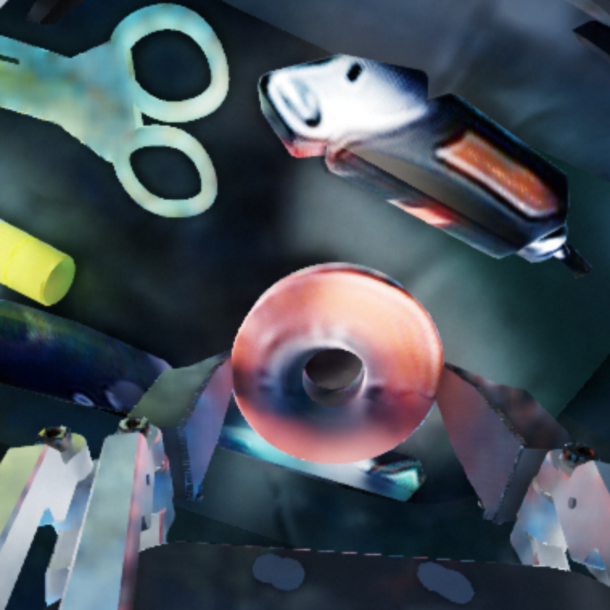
1. Taking the red tape roll at [319, 427] as the reference, how far behind it is the green scissors at [108, 113] in depth?
Roughly 1.7 inches.
2. How far is the point at [247, 4] from me, looking through this camera?
Roughly 6.4 inches.
3. What's the depth to the point at [45, 507]?
Roughly 1.8 inches.
4. From where this photo was taken, how far away is the point at [311, 124]?
Roughly 6.0 inches.
5. How much further away from here is the point at [242, 229] than the point at [277, 343]?
Roughly 2.6 inches.
6. Between the green scissors at [108, 113] and the red tape roll at [319, 427], what's the distance?
Roughly 5.7 inches.
7. the depth at the point at [20, 32]?
Roughly 6.6 inches.
